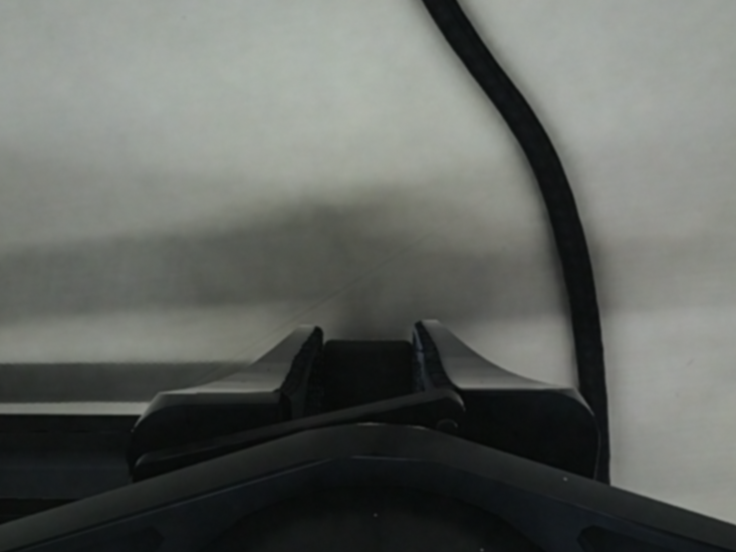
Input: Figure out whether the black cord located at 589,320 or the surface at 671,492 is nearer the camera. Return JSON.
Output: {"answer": "black cord located at 589,320"}
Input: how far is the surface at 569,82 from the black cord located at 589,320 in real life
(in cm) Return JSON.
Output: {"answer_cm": 6.8}
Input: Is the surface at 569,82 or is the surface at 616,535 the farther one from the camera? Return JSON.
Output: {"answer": "surface at 569,82"}
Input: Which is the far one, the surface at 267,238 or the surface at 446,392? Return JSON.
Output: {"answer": "surface at 267,238"}
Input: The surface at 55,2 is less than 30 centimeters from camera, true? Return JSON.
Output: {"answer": true}
